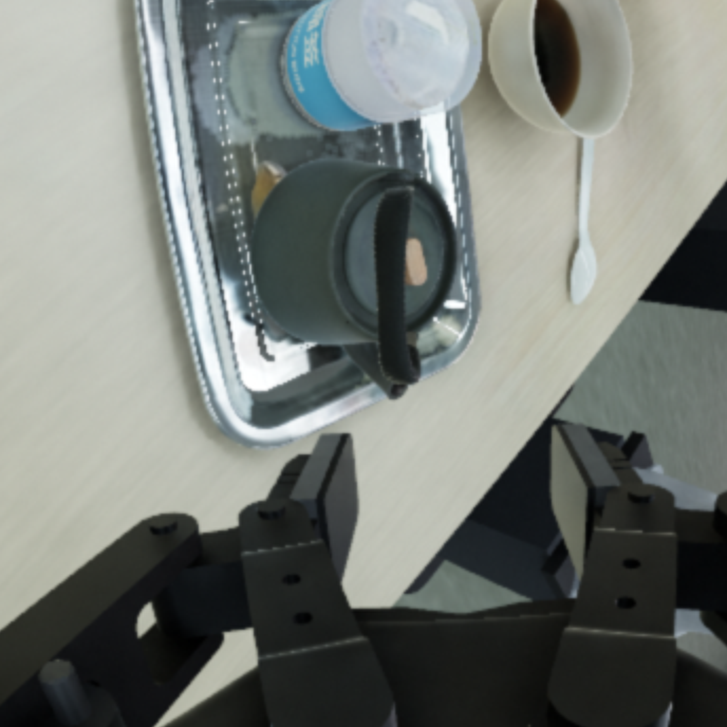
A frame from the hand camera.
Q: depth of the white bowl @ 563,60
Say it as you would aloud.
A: seventeen inches
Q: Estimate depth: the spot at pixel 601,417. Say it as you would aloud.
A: seventy-five inches
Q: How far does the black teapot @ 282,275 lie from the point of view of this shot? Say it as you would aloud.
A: twelve inches
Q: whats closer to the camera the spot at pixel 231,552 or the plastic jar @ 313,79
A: the spot at pixel 231,552
